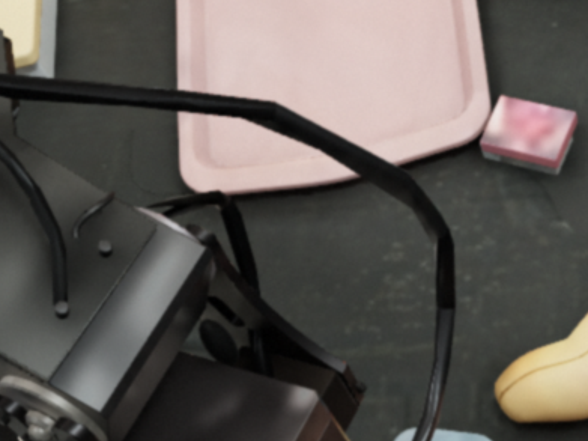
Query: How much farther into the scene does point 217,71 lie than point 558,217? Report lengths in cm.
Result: 9.2 centimeters
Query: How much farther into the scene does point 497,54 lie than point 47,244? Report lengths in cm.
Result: 35.2 centimeters
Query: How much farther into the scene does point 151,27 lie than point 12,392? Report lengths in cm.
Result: 42.3 centimeters
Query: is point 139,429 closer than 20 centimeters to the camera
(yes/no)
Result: no
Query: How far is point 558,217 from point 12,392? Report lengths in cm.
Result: 34.9 centimeters
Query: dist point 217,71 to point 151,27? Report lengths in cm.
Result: 5.4 centimeters
